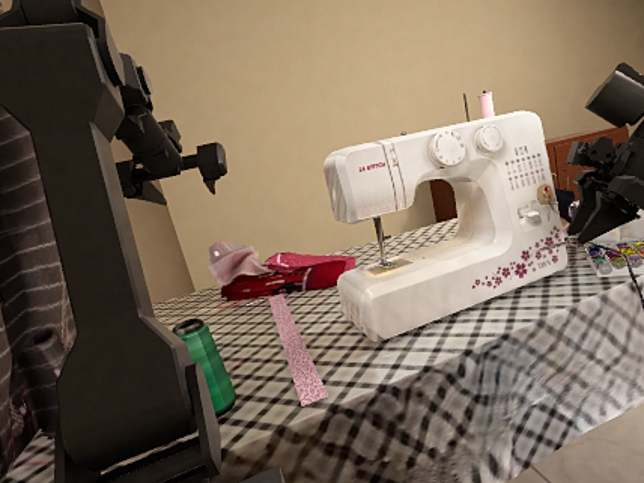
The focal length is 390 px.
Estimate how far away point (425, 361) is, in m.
0.483
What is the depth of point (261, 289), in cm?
90.7
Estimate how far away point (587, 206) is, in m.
0.598
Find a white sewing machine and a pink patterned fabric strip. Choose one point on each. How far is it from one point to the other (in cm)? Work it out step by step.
White sewing machine: at (503, 145), depth ≈ 60.7 cm
Pink patterned fabric strip: at (306, 387), depth ≈ 47.5 cm
Difference in the image plane ≈ 43.2 cm
Depth difference = 60.7 − 47.5 = 13.2 cm
Straight-line distance = √(difference in the image plane² + depth difference²) = √(43.2² + 13.2²) = 45.2 cm
